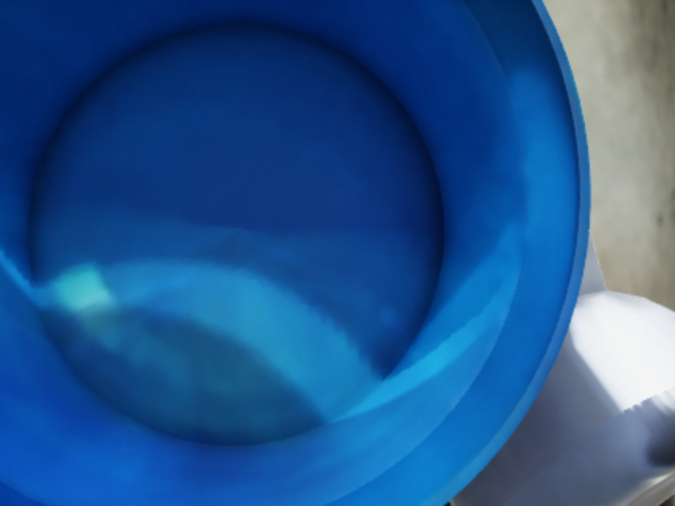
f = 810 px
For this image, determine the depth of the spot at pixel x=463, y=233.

237 mm

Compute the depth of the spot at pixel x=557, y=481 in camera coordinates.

219 mm

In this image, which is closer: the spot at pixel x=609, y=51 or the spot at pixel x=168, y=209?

the spot at pixel x=168, y=209

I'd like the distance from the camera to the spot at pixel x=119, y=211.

258 mm

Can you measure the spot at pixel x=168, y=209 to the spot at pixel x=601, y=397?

142 mm

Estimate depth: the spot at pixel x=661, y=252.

291 mm

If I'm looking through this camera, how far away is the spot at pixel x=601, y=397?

211 mm

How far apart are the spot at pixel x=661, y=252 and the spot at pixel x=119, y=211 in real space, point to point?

191 mm

